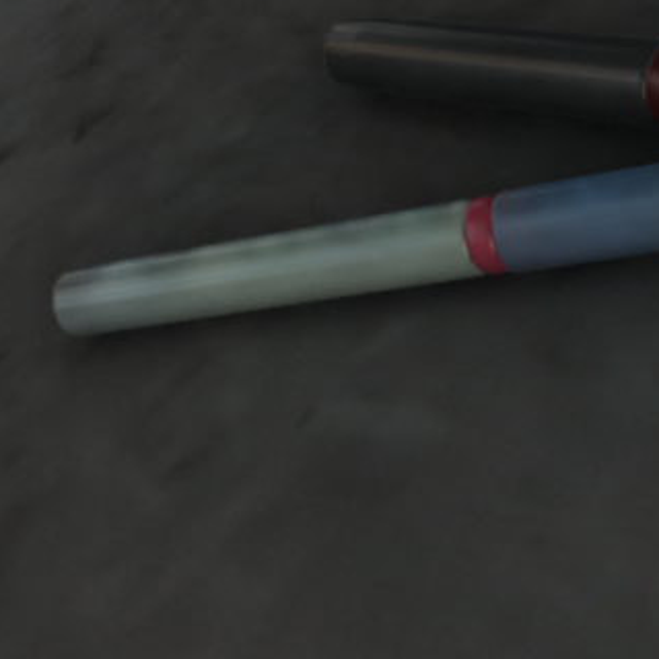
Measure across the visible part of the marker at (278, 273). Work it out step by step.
True size ≈ 1.3 cm
Edges: (272, 235), (284, 304)
Apparent size = √((284 - 272)² + (304 - 235)²) = 70 px
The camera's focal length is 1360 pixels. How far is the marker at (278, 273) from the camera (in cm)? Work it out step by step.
Distance = focal length · true size / apparent size = 1360 · 1.3 / 70 = 25.3 cm
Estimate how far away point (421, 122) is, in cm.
28.0
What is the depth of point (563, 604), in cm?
17.5
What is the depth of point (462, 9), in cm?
31.1
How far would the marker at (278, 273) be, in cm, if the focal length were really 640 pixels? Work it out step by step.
Distance = focal length · true size / apparent size = 640 · 1.3 / 70 = 11.9 cm
